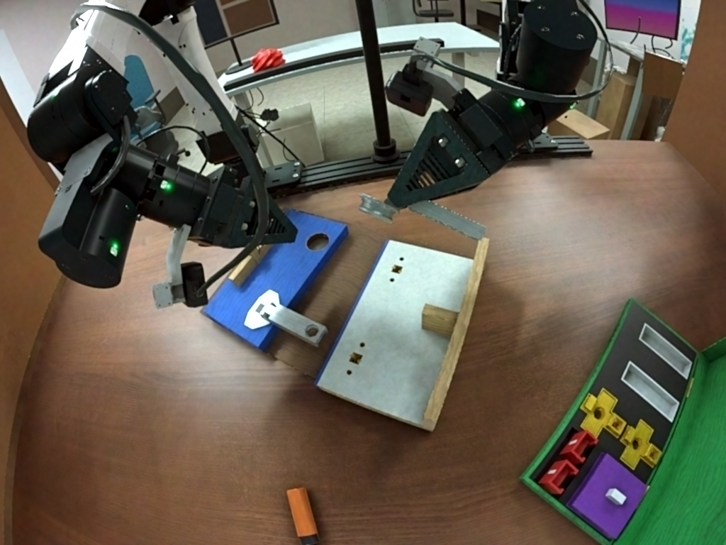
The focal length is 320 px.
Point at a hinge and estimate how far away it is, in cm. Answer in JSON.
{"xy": [439, 216], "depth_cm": 25.8}
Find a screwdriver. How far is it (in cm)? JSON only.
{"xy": [300, 502], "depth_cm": 25.0}
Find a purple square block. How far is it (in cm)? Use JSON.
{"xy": [615, 487], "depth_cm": 18.9}
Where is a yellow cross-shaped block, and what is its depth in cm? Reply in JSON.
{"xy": [639, 434], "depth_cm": 21.9}
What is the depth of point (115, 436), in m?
0.32
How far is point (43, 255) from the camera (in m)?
0.48
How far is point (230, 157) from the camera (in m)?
0.47
